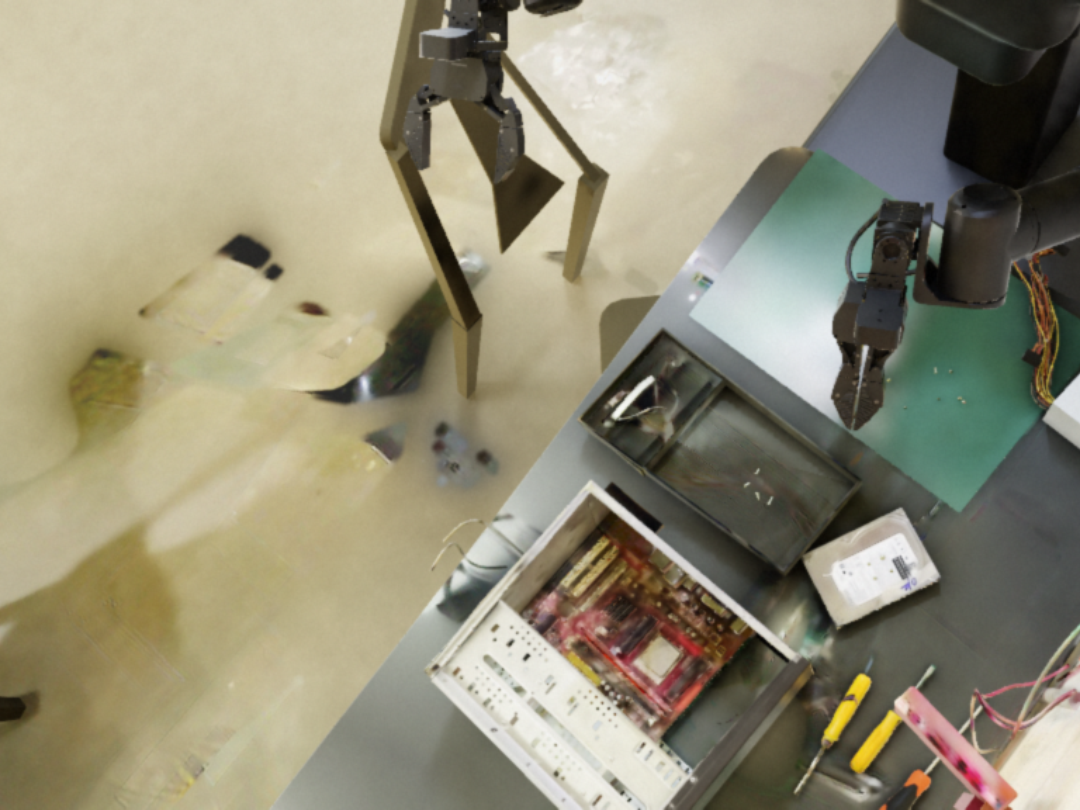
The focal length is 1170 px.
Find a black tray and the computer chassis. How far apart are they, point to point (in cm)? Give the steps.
Black tray: pixel (675, 419), depth ≈ 153.8 cm
Computer chassis: pixel (619, 646), depth ≈ 148.8 cm
Difference across the image ≈ 29.9 cm
Depth difference = 153.8 − 148.8 = 5.0 cm
Straight-line distance = √(difference across the image² + depth difference²) = √(29.9² + 5.0²) = 30.3 cm
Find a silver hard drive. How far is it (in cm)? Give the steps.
Position in the image: (854, 580)
Opposite edges: (818, 592), (922, 542)
Apparent span = √((922 − 818)² + (592 − 542)²) = 115 px
Real span ≈ 14.1 cm
Depth = focal length × real span ÷ apparent span = 1170 × 14.1 ÷ 115 = 143.5 cm
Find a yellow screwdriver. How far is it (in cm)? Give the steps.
Position in the image: (841, 715)
Opposite edges: (795, 794), (866, 676)
Apparent span = √((866 − 795)² + (794 − 676)²) = 138 px
Real span ≈ 16.6 cm
Depth = focal length × real span ÷ apparent span = 1170 × 16.6 ÷ 138 = 140.7 cm
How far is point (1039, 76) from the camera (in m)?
1.63
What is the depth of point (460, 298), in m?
1.94
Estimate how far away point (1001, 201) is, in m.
1.25
